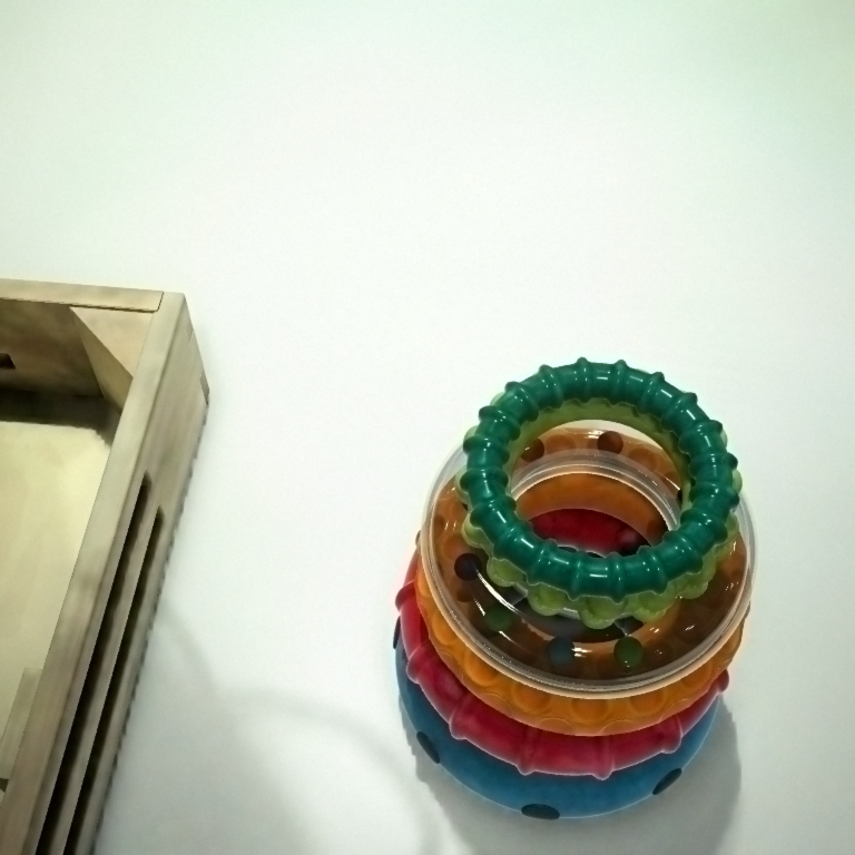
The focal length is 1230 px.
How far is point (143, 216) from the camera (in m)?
0.50
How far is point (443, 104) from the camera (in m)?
0.53
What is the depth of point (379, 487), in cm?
42.2
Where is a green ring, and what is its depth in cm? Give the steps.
Position in the image: (498, 521)
Endpoints: (466, 469), (736, 491)
Span in pixels = sqrt((736 - 466)**2 + (491 - 469)**2) = 271 px
True span ~ 6.1 cm
Depth = focal length * true span / span in pixels = 1230 * 6.1 / 271 = 27.7 cm
